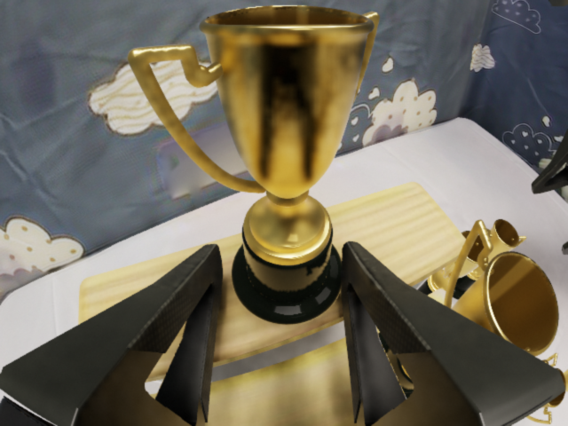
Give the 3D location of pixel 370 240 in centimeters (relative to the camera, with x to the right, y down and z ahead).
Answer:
(4.1, 1.3, 12.1)

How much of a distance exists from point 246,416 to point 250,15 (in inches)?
6.24

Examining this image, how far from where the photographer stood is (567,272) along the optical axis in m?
0.24

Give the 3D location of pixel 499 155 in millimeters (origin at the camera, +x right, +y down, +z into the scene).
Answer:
(443, -118, 413)

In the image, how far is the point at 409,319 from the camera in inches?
1.78

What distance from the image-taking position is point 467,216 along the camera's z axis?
31.4 centimetres

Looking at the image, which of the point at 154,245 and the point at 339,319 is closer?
the point at 339,319

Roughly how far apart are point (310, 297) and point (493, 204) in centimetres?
39.6

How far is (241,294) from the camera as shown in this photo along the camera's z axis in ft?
0.33

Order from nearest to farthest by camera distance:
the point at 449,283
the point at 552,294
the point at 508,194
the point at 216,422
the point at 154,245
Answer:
1. the point at 552,294
2. the point at 449,283
3. the point at 216,422
4. the point at 154,245
5. the point at 508,194

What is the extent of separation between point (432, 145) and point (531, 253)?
0.830ft

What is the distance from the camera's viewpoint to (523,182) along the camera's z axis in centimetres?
36.4

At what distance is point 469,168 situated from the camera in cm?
38.2

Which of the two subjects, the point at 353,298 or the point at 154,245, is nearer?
the point at 353,298

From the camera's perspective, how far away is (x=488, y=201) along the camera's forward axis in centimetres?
33.1

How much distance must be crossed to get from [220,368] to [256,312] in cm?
15.5

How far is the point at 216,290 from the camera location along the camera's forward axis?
0.291ft

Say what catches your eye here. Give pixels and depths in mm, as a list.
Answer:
- gold trophy (524, 323): 55 mm
